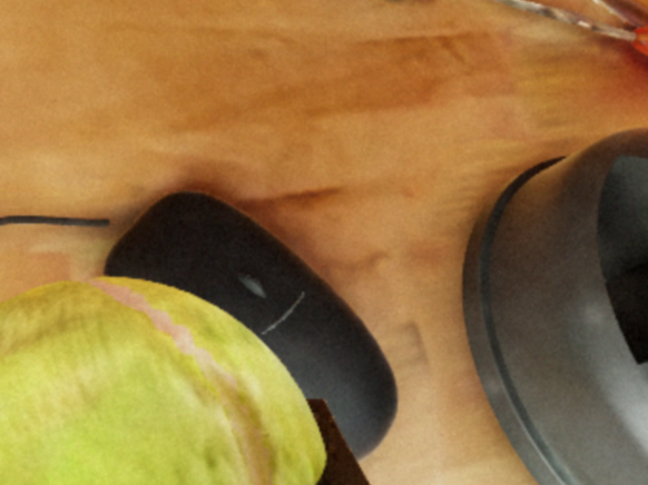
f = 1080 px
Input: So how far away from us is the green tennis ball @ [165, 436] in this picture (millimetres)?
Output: 129 mm.
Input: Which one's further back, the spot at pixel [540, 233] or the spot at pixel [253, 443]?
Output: The spot at pixel [540, 233].
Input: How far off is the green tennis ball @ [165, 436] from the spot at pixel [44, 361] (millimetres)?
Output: 18 mm.
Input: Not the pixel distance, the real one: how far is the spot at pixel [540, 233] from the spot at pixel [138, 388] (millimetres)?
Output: 304 mm.
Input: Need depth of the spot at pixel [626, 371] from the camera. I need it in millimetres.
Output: 388 mm.
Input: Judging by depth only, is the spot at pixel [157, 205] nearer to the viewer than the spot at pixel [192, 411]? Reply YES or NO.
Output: NO.
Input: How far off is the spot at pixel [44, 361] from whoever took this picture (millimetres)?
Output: 132 mm.
